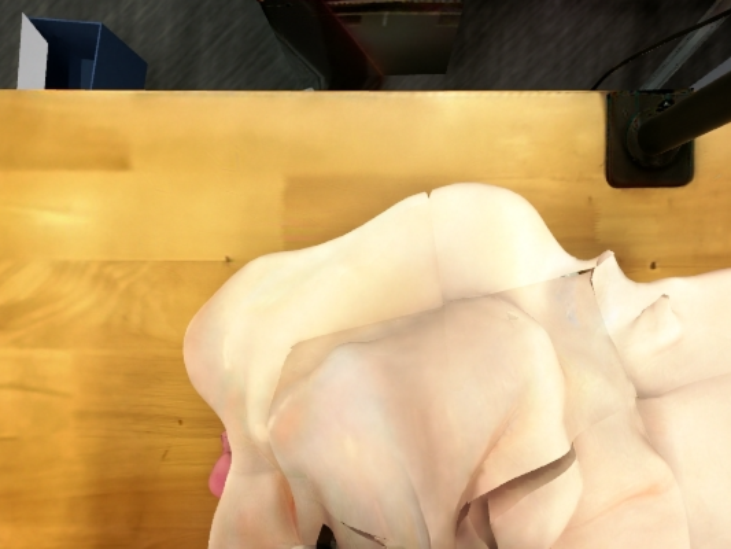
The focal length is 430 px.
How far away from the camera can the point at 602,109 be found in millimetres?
359

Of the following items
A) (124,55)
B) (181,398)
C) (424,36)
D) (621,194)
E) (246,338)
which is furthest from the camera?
(124,55)

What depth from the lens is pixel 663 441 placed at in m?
0.195

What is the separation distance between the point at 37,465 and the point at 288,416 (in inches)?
13.97

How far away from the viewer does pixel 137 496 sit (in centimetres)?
38.3

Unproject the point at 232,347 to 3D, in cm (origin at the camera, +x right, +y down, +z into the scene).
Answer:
(-7.0, 3.9, 23.5)

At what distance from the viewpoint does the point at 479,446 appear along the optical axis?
13.9cm

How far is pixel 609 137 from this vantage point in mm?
352

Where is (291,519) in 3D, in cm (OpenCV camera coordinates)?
(-3.5, 11.8, 21.1)

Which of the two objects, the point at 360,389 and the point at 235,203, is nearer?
the point at 360,389

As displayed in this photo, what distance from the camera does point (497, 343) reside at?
0.529 ft

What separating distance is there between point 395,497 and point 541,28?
4.703 ft

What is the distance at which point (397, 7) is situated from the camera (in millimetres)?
969

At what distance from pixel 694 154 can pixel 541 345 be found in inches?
12.29

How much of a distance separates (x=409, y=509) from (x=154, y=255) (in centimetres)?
32.8

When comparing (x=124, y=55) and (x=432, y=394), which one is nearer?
(x=432, y=394)

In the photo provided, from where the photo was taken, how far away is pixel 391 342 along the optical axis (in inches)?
6.76

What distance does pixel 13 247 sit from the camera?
390 mm

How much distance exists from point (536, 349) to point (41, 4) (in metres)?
1.734

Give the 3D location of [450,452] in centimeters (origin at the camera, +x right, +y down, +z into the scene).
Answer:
(2.7, 5.6, 13.6)

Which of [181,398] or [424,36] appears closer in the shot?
[181,398]

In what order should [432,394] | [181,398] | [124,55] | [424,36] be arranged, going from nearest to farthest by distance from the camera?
[432,394] → [181,398] → [424,36] → [124,55]

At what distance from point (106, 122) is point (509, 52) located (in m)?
1.180
